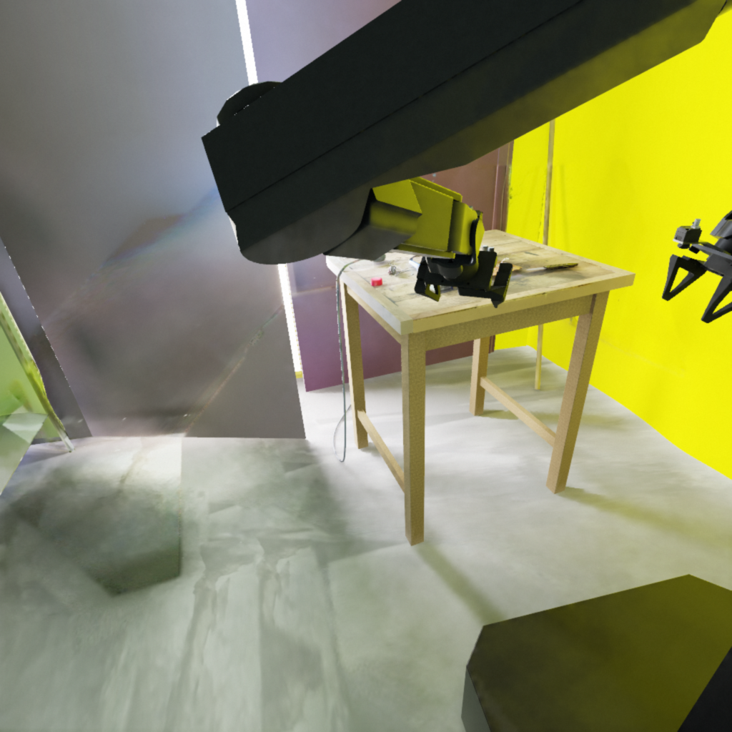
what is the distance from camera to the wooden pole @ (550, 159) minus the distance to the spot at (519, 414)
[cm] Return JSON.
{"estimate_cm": 29.0}
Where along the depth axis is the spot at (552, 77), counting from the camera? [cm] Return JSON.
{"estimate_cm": 25.6}
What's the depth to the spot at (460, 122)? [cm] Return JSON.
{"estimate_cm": 27.3}
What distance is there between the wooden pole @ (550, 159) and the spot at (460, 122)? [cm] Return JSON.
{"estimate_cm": 194.4}
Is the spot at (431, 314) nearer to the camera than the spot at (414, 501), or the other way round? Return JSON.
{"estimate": "spot at (431, 314)"}
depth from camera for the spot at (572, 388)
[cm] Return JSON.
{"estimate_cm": 130.0}
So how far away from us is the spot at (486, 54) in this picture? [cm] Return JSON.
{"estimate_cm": 24.9}
